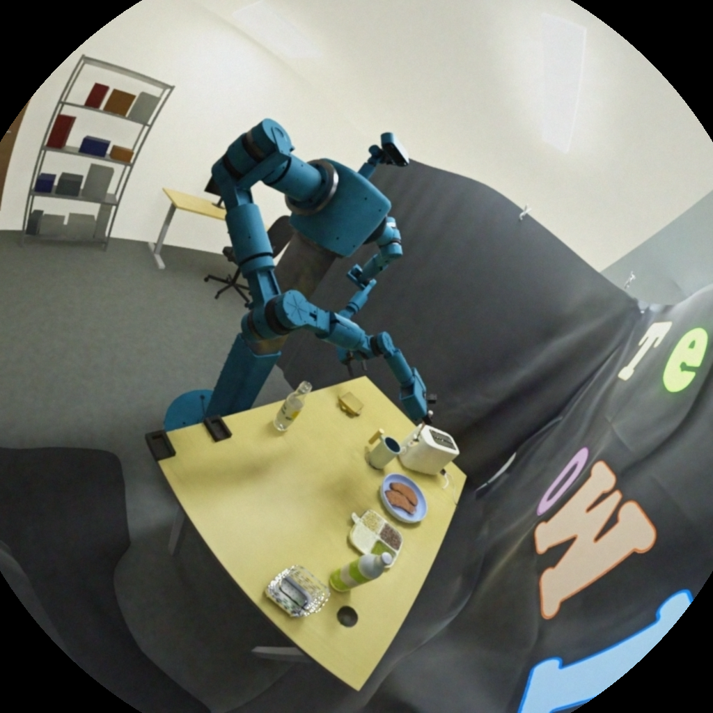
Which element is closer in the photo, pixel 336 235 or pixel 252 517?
pixel 252 517

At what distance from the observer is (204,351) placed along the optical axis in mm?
2047

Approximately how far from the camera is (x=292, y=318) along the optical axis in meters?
0.532

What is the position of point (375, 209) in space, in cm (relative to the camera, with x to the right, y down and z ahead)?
(6.0, -45.8, 81.6)

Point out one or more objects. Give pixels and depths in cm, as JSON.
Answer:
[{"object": "grey-green mug", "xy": [385, 451], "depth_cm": 99.2}, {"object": "green soda bottle", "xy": [367, 569], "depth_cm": 49.6}, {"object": "light blue plate", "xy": [422, 512], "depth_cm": 93.0}, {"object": "white divided tray", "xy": [363, 535], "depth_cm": 71.9}, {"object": "clear bottle", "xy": [282, 424], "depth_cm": 88.7}, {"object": "silver wire utensil holder", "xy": [287, 579], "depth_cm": 50.6}]

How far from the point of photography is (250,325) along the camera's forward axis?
1.885 ft

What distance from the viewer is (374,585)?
1.992 ft

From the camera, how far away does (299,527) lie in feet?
2.143

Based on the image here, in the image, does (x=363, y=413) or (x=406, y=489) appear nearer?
(x=406, y=489)

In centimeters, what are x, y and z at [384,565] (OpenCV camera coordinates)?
(5.8, 43.9, 49.1)

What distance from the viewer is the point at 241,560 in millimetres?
491

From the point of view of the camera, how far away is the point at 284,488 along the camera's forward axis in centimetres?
73.2

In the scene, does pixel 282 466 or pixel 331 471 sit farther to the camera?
pixel 331 471

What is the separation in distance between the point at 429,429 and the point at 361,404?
320 millimetres

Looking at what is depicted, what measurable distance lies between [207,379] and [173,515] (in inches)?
41.19

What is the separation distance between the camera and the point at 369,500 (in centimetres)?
87.7

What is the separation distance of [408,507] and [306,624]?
0.571m

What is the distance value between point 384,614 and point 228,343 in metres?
2.278
